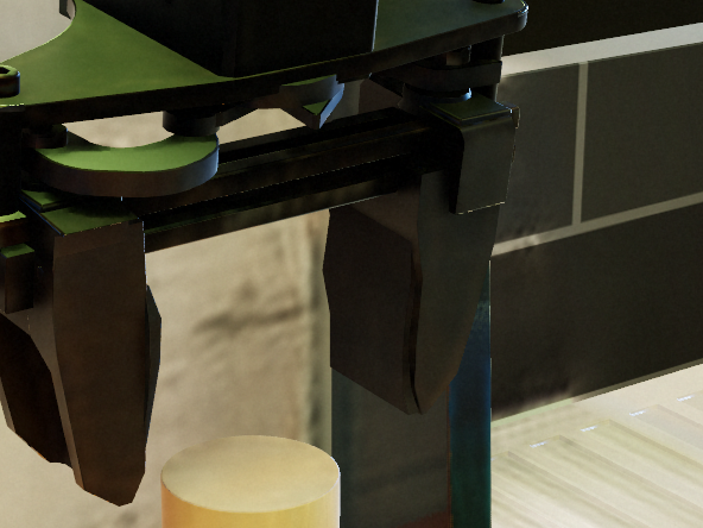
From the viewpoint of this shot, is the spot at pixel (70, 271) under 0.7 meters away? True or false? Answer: True
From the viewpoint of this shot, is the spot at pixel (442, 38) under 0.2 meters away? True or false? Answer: False
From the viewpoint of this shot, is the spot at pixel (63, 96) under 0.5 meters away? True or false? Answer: True
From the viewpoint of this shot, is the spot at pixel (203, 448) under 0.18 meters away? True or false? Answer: False
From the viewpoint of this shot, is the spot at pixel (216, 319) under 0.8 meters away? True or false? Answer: True
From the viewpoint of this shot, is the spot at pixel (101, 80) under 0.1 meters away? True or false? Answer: False
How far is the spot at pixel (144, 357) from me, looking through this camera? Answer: 0.317 meters
